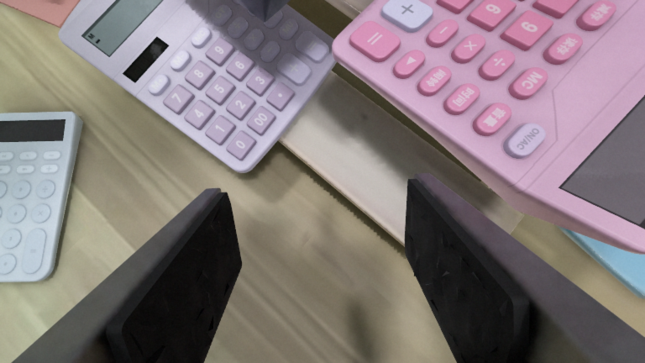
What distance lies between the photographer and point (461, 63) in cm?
12.1

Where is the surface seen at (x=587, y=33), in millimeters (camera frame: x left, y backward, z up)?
(-109, -116, 61)

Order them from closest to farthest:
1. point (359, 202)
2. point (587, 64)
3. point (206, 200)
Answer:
1. point (206, 200)
2. point (587, 64)
3. point (359, 202)

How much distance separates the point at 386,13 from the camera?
0.439ft

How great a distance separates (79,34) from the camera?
177 millimetres

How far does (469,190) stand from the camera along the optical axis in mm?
186

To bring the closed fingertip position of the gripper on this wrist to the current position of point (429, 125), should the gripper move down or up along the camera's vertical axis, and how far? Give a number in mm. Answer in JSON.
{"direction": "up", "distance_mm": 35}

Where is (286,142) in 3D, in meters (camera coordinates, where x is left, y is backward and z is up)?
(0.025, -0.199, 0.027)

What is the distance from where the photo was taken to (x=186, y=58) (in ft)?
0.620

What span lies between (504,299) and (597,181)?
0.090 m

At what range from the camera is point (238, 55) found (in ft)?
0.633

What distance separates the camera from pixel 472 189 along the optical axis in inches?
7.33

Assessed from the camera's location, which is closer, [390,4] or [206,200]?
[206,200]

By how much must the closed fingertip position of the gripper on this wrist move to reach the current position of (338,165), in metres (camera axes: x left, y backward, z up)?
(-0.011, -0.115, 0.023)

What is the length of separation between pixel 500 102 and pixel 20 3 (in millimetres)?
435

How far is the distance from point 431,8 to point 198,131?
0.497ft

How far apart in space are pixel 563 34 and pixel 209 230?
155 mm

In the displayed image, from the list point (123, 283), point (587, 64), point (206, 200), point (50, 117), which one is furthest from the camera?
point (50, 117)

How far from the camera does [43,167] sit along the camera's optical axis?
0.232 meters

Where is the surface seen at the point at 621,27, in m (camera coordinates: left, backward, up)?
(-0.121, -0.114, 0.062)

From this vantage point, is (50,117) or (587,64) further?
(50,117)

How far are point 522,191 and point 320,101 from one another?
0.140 metres

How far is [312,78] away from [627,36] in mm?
156

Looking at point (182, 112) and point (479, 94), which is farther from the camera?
point (182, 112)

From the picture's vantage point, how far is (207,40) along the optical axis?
19.4cm

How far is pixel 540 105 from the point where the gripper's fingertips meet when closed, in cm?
9.9

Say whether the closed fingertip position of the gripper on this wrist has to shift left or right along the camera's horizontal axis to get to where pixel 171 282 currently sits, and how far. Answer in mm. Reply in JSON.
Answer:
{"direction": "left", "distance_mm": 24}
